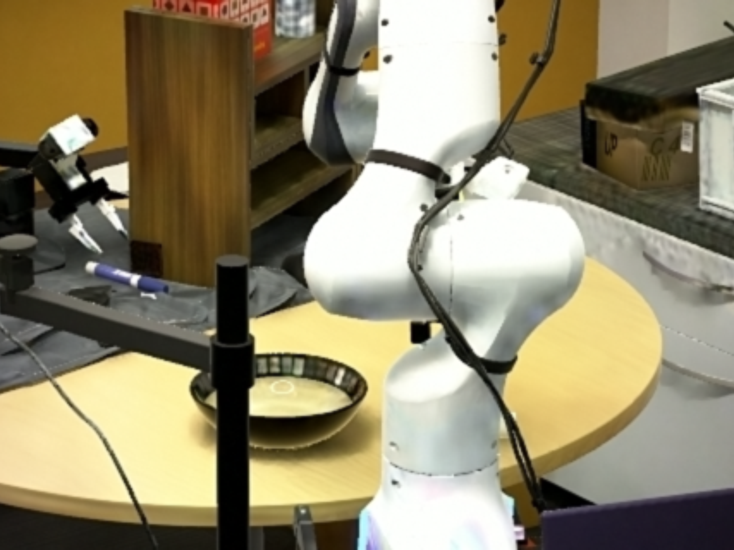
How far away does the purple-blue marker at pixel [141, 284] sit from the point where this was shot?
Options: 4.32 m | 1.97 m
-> 4.32 m
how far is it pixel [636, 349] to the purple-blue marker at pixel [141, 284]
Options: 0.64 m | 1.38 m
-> 0.64 m
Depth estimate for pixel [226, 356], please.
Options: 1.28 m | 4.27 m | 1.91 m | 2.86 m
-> 2.86 m
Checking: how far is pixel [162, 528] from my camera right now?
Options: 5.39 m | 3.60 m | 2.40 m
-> 5.39 m
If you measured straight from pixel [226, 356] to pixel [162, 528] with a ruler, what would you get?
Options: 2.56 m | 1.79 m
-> 2.56 m
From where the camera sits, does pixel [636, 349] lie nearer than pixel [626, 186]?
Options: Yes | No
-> Yes
